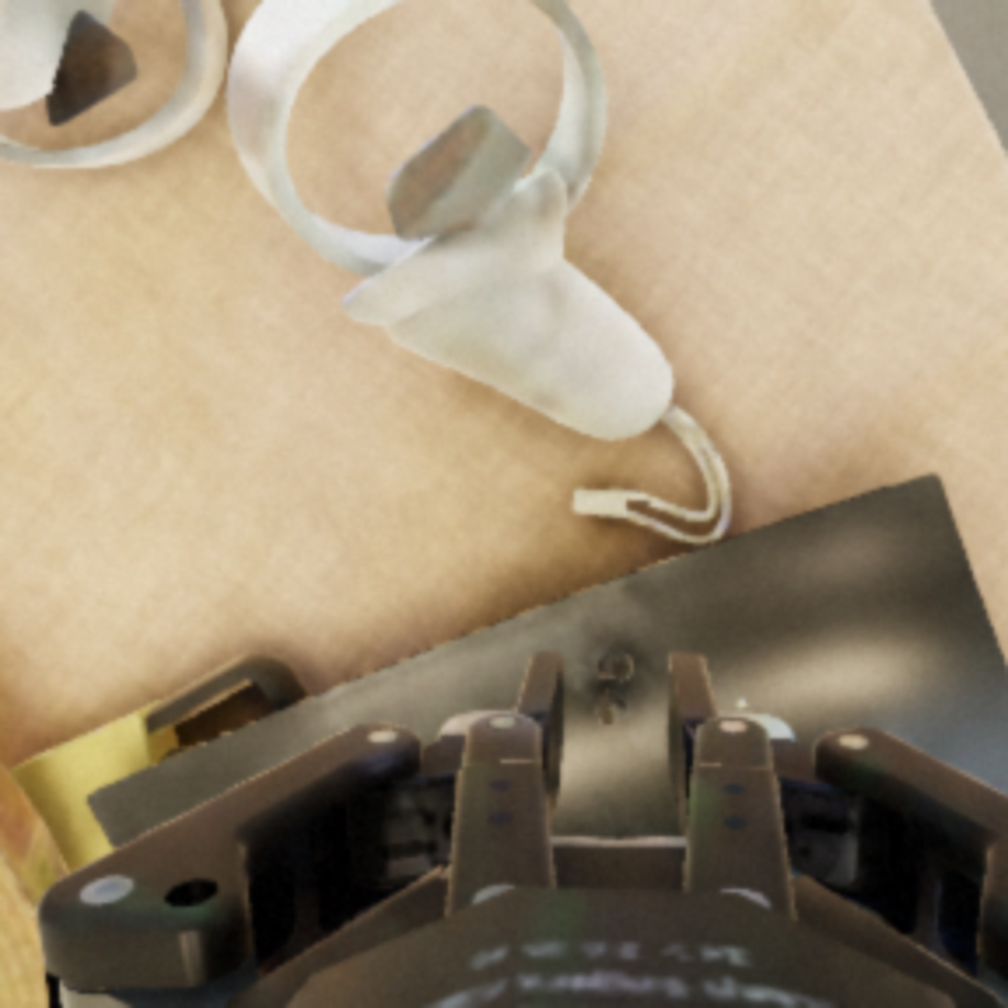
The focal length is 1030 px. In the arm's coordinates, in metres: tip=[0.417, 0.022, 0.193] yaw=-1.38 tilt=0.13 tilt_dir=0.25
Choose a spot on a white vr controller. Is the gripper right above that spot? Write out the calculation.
White vr controller: pixel (502, 302)
Where the gripper would land: (621, 618)
Error right in the picture ≈ -0.030 m
Error up in the picture ≈ 0.088 m
Picture right, in the arm's axes = (cos(yaw), sin(yaw)) = (cos(-1.38), sin(-1.38)) = (0.190, -0.982)
Picture up, in the arm's axes = (-sin(yaw), cos(yaw)) = (0.982, 0.190)
Move = error right * picture right + error up * picture up = -0.030 * (0.190, -0.982) + 0.088 * (0.982, 0.190) = (0.081, 0.046) m
Target = tip + move = (0.417, 0.022) + (0.081, 0.046) = (0.498, 0.068) m
Distance to move = sqrt(0.081^2 + 0.046^2) = 0.093 m
Lined up (within 0.02 m)? 0.093 >= 0.02, so no
